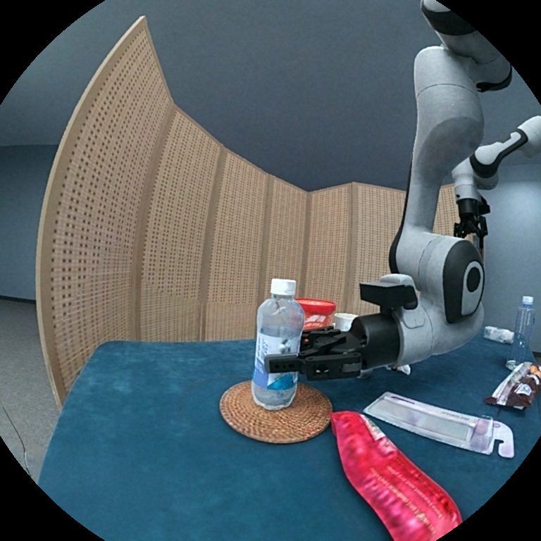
Order the red snack package at (383, 475) and the water bottle at (277, 327) by distance to the camera: which is closest?
The red snack package

Tell me how far into the scene the white tube at (501, 334) sits, measured from the camera.
~445 mm

Report the depth value at point (277, 261).
~1685 mm

how about point (452, 330), is it farther than 400 mm from the camera
No

